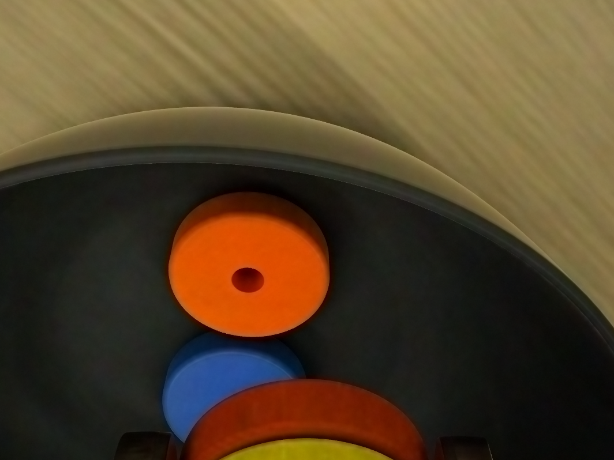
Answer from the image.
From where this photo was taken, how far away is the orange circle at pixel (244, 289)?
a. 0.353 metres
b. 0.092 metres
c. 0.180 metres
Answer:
c. 0.180 metres
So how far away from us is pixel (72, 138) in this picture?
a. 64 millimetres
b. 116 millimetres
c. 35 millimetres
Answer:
b. 116 millimetres
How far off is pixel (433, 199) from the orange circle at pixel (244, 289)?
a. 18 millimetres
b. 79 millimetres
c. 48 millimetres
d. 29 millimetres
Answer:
b. 79 millimetres
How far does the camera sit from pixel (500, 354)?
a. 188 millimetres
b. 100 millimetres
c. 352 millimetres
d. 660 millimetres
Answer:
a. 188 millimetres
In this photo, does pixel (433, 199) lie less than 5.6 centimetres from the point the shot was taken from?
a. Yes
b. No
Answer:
b. No
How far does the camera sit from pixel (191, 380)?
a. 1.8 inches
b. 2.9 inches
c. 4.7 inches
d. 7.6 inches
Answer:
d. 7.6 inches
